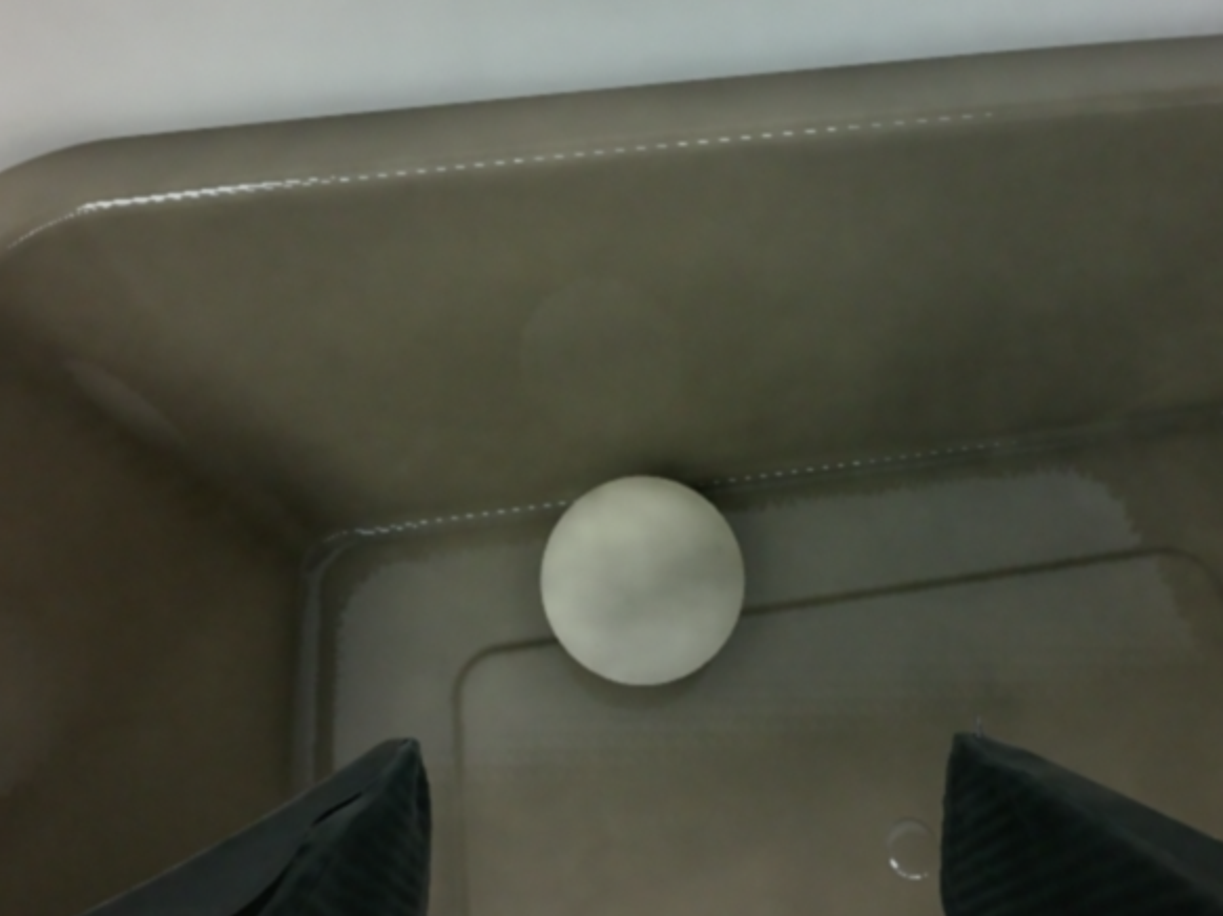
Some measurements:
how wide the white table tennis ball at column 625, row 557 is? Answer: Somewhere near 3.8cm.
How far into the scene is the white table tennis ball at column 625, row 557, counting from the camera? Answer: Looks like 13.7cm.
